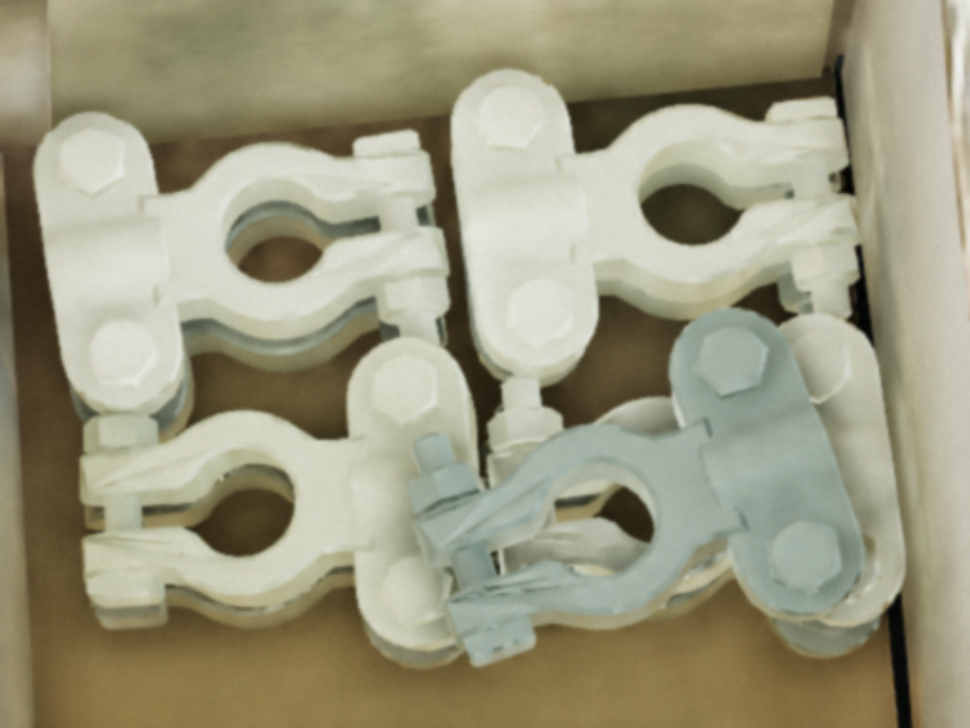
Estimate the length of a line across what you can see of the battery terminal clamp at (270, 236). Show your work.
Actual span ≈ 5.8 cm
Opposite edges: (47, 275), (415, 212)
Span in the image = √((415 - 47)² + (275 - 212)²) = 373 px
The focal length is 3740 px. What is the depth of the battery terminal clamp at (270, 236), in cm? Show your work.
Distance = focal length × actual span / span in the image = 3740 × 5.8 / 373 = 58.2 cm
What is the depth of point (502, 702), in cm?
59.4
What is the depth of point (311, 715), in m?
0.595
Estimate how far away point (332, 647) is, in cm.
59.7
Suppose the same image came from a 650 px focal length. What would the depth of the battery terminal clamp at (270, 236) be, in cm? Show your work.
Distance = focal length × actual span / span in the image = 650 × 5.8 / 373 = 10.1 cm
